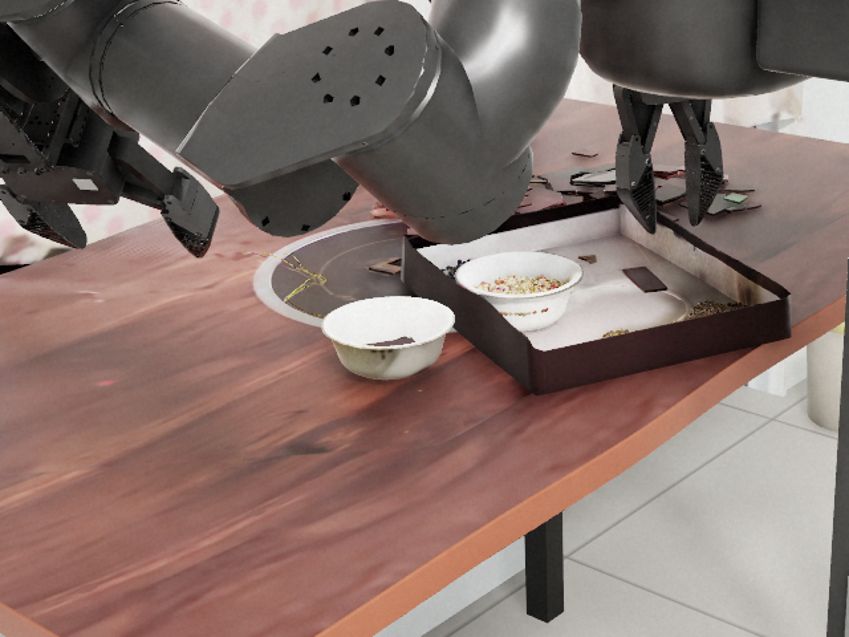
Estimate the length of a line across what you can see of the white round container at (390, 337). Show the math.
Actual size ≈ 9.4 cm
Endpoints: (328, 337), (444, 337)
Size in pixels = 444 - 328 = 116 px
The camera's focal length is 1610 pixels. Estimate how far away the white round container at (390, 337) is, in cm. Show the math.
Depth = focal length · actual size / size in pixels = 1610 · 9.4 / 116 = 130.5 cm
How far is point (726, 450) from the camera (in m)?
2.778
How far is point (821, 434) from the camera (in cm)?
281.7
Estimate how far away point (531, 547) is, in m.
2.283
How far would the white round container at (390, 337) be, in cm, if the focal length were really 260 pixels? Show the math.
Depth = focal length · actual size / size in pixels = 260 · 9.4 / 116 = 21.1 cm
